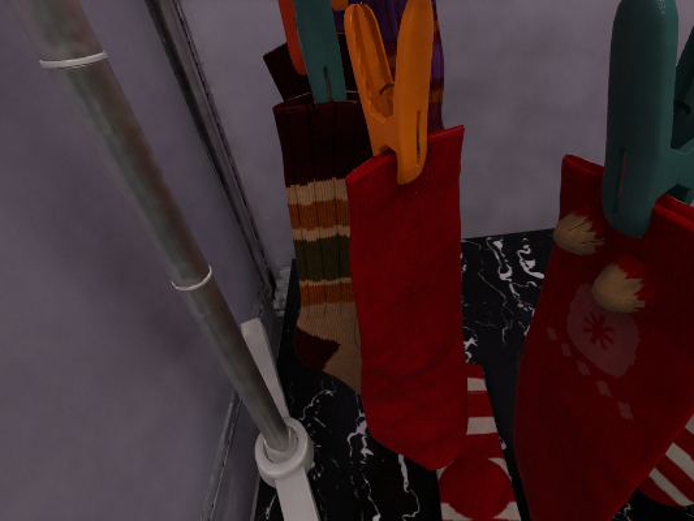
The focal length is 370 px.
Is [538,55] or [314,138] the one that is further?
[538,55]

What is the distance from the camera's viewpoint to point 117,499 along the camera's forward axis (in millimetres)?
270

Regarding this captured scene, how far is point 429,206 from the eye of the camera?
0.17m

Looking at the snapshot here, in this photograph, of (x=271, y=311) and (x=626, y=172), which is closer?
(x=626, y=172)

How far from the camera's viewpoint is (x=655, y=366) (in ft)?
0.38

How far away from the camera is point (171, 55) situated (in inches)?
16.29

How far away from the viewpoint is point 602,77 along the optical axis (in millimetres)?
468

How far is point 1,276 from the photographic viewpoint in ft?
0.67

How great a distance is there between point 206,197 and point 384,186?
15.04 inches

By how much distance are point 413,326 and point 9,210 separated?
0.24 metres

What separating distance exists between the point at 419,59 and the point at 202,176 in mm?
404

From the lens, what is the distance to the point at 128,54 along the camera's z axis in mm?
339

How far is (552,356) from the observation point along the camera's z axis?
0.552 feet

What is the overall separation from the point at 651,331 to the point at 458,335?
0.12 metres

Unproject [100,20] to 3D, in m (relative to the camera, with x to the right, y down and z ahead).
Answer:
(-0.204, -0.199, 0.308)

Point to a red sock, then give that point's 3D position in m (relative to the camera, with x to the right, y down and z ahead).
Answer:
[576,401], at (0.101, 0.062, 0.159)

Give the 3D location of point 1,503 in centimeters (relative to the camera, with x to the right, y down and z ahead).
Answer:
(-17.8, 12.6, 19.3)
